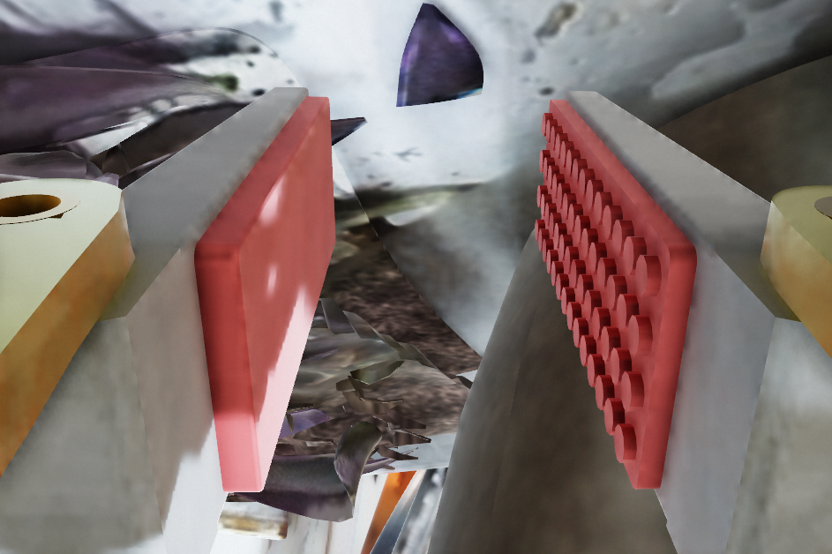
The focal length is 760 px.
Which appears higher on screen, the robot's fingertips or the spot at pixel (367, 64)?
In the image, the spot at pixel (367, 64) appears higher than the robot's fingertips.

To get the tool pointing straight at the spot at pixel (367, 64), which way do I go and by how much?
Adjust 12 mm to the left and 9 mm up.

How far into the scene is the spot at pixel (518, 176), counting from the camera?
The spot at pixel (518, 176) sits about 176 mm away.

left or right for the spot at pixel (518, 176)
It's right for the spot at pixel (518, 176).

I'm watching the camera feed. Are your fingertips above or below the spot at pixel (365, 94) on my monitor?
The fingertips appear below the spot at pixel (365, 94) in the image.

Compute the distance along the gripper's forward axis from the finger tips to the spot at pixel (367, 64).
Roughly 41 mm.

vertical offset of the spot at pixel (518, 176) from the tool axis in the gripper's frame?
In gripper coordinates, the vertical correction needed to align with the spot at pixel (518, 176) is 20 mm down.

